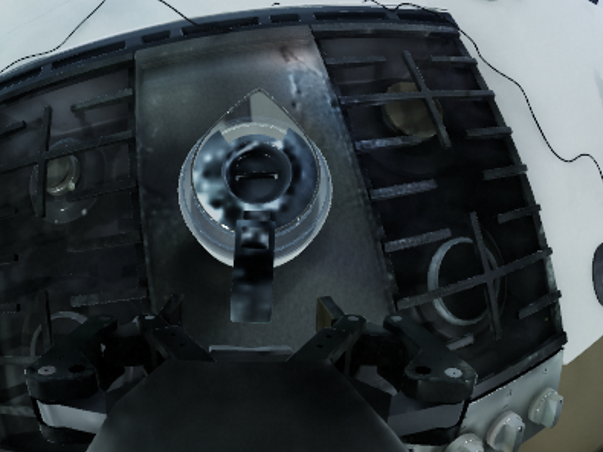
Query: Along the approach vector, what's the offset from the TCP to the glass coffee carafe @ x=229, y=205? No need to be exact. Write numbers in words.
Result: five centimetres
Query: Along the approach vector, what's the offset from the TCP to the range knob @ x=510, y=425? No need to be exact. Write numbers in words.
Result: six centimetres
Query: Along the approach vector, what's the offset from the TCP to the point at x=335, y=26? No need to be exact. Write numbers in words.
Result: twenty-three centimetres
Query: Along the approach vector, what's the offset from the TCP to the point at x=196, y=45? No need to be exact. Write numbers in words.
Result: twenty-one centimetres
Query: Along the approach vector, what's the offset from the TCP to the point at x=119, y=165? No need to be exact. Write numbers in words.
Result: twenty-three centimetres
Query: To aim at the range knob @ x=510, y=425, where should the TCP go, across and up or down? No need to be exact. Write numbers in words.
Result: right: thirty centimetres, down: twenty centimetres
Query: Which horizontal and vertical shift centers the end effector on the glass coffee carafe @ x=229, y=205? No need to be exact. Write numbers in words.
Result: left: one centimetre, up: six centimetres
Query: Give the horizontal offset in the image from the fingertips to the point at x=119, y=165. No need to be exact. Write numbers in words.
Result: left: seventeen centimetres
